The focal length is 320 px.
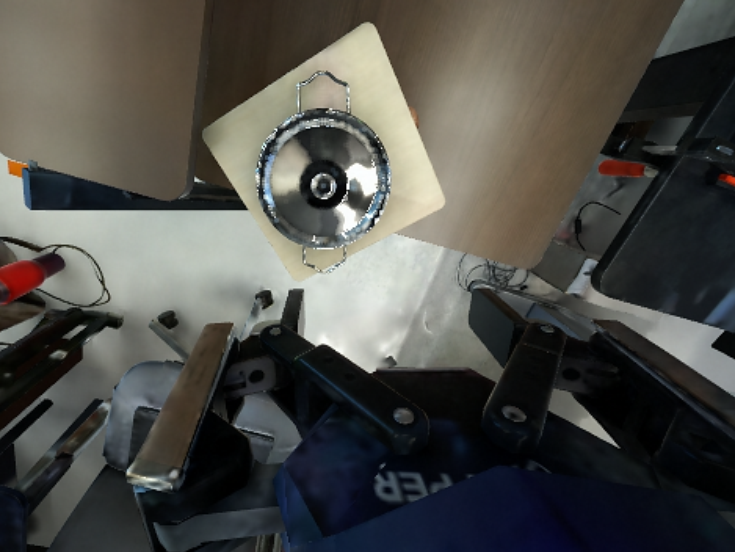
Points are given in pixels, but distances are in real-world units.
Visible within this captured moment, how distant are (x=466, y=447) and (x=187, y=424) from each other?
6.4 centimetres

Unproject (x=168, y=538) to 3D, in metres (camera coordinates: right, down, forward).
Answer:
(-0.042, 0.054, 0.060)

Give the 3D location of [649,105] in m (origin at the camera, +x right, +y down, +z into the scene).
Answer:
(0.428, -0.267, 0.559)

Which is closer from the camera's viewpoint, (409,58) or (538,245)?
(409,58)

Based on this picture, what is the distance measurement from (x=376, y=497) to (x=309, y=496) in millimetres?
13

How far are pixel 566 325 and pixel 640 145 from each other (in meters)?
0.83

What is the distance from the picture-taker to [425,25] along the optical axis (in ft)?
1.06

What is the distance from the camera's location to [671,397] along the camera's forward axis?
3.78 inches

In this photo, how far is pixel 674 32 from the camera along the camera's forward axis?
3.390ft

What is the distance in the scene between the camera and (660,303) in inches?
18.85

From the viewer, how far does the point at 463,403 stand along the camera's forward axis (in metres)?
0.09

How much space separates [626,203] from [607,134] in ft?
3.38

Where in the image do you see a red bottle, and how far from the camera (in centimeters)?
(21, 279), 82.5 centimeters

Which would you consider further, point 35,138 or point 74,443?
point 74,443

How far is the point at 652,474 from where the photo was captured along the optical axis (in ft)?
0.26

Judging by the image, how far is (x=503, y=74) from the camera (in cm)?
35.0

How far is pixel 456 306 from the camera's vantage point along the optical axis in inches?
50.79

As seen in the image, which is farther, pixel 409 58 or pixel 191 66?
pixel 409 58
